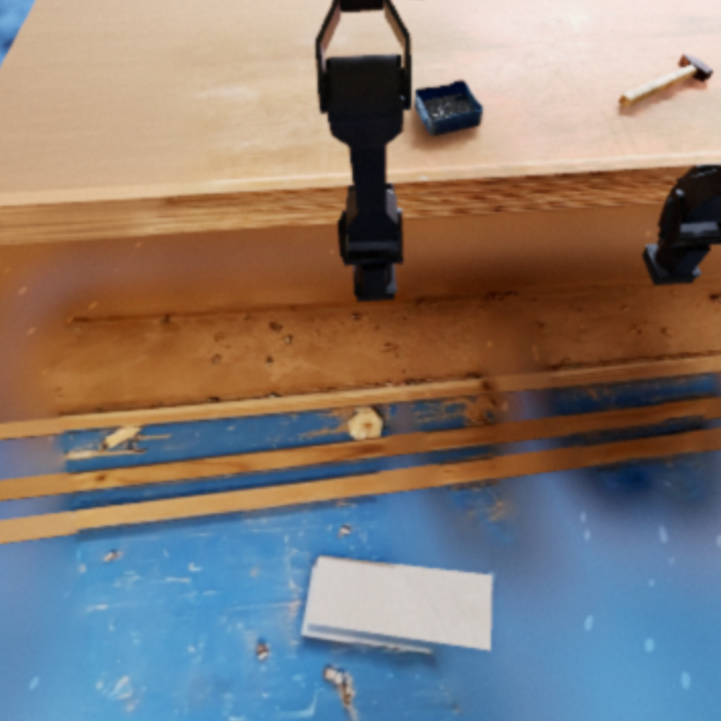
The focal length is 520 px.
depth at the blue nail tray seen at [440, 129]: 97.3 cm
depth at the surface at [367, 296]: 80.1 cm
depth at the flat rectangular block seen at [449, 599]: 87.8 cm
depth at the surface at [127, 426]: 105.1 cm
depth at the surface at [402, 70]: 45.2 cm
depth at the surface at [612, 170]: 91.5 cm
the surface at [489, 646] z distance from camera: 84.6 cm
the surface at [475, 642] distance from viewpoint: 85.0 cm
